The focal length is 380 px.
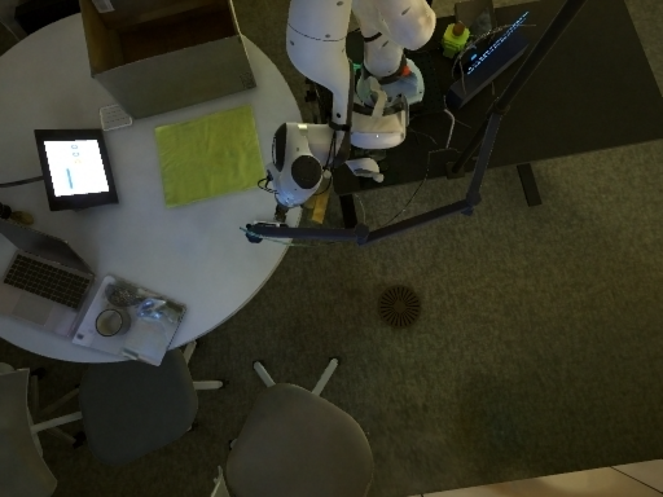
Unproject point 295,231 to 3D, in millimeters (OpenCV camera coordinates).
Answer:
(-74, -36, 786)

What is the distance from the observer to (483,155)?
2.845 ft

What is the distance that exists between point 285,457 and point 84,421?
767mm

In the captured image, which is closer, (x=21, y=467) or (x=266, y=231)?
(x=266, y=231)

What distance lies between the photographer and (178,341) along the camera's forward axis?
1228mm

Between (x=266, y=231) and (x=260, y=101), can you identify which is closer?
(x=266, y=231)

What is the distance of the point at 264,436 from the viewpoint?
4.570ft

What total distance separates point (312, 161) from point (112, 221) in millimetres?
877

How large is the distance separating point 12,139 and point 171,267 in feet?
2.565

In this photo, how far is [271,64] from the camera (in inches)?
56.45

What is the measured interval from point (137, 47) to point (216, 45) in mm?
487

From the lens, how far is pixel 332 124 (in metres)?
0.852

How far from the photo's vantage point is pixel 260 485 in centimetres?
136.7

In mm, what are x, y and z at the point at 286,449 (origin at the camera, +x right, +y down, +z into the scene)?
(-162, 731, 1381)

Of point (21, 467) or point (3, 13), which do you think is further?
point (3, 13)

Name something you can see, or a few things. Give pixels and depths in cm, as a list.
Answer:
- yellow green cloth (202, 148): 136.3 cm
- flat rectangular slab (148, 330): 122.9 cm
- stop button (453, 34): 128.9 cm
- black tablet console (77, 179): 127.8 cm
- chair (294, 421): 139.1 cm
- silver laptop (55, 302): 124.5 cm

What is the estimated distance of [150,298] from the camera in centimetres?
124.9

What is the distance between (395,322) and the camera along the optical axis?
1.925 m
